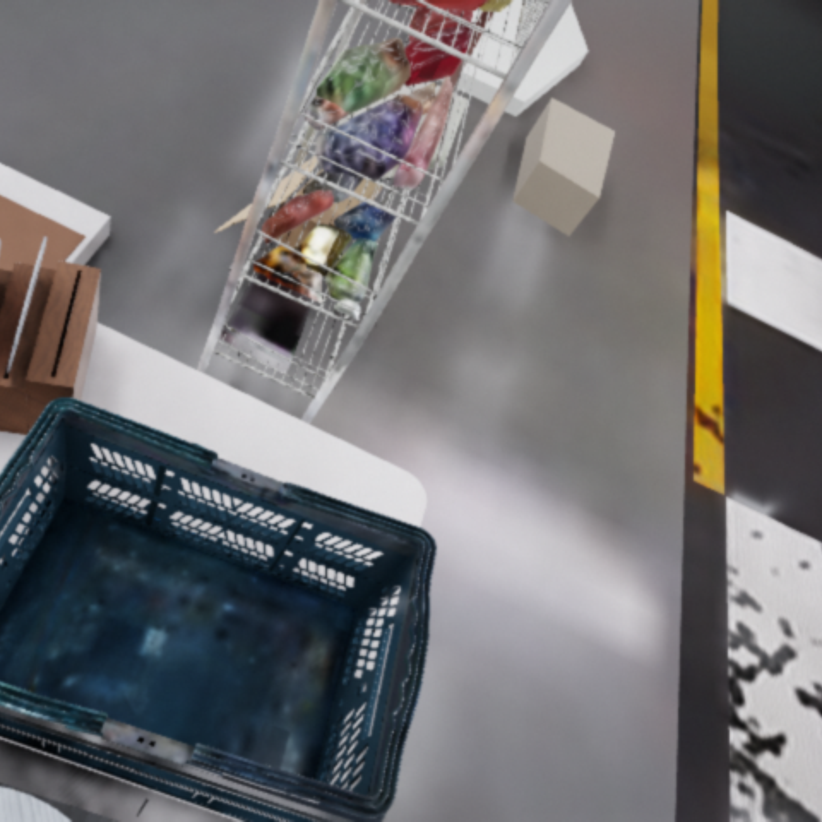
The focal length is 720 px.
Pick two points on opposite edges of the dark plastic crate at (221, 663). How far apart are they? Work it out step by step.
Physical span ~ 24.9 cm
Edges: (124, 780), (241, 466)
Span in pixels = sqrt((241 - 124)**2 + (780 - 466)**2) = 335 px
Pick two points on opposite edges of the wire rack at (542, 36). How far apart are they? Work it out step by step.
Physical span ~ 27.1 cm
Edges: (280, 121), (438, 218)
Span in pixels = sqrt((438 - 280)**2 + (218 - 121)**2) = 185 px
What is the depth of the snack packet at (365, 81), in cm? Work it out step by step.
Physical span ~ 9.9 cm
Edges: (349, 48), (376, 102)
Span in pixels = sqrt((376 - 349)**2 + (102 - 48)**2) = 60 px
Distance = focal length * physical span / span in pixels = 720 * 9.9 / 60 = 118.8 cm
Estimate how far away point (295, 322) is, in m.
1.595
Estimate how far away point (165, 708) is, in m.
0.577
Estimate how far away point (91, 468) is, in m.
0.584
